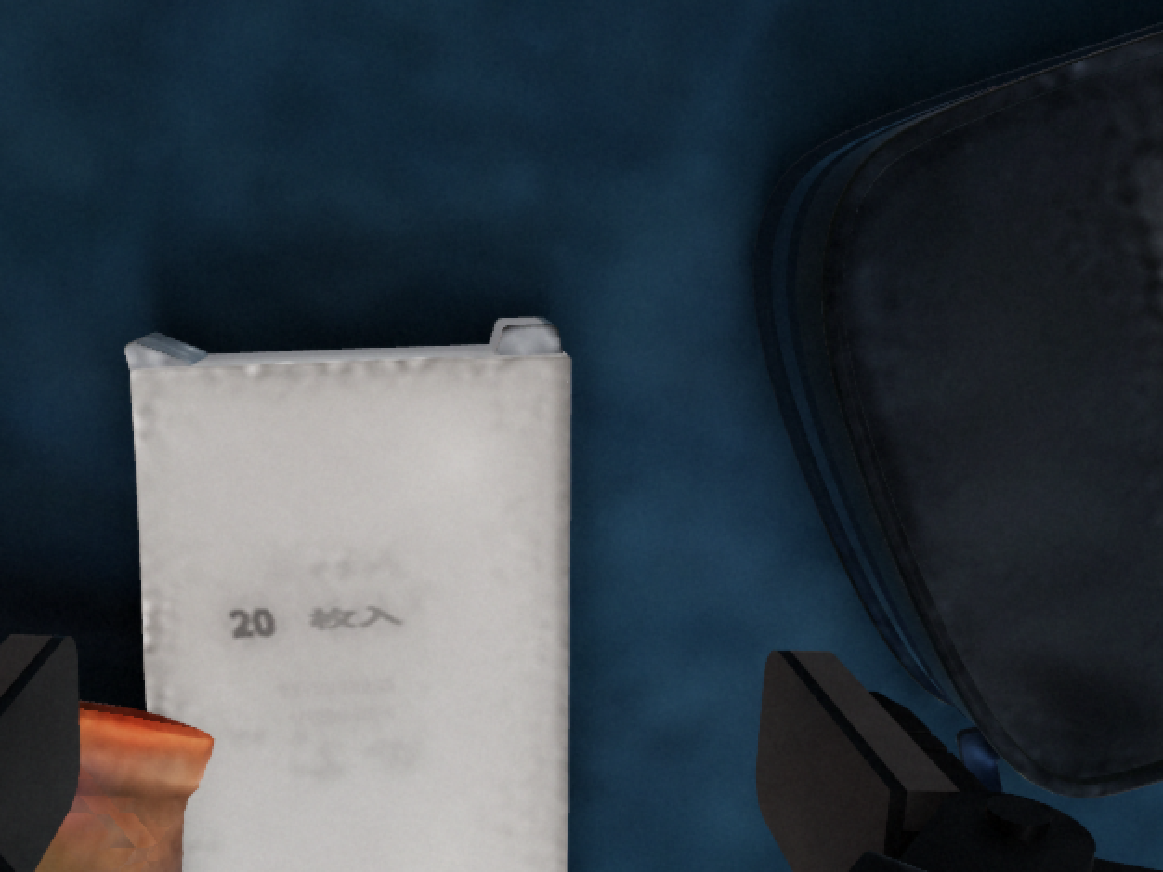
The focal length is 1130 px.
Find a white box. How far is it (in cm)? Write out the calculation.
Location: (327, 804)
Edge pixels: (143, 661), (569, 637)
Span in the image = sqrt((569 - 143)^2 + (661 - 637)^2) = 427 px
Physical span ≈ 7.6 cm
Distance = focal length * physical span / span in the image = 1130 * 7.6 / 427 = 20.1 cm
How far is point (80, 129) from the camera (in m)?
0.21
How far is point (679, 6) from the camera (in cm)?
20.8
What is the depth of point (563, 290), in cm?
21.6
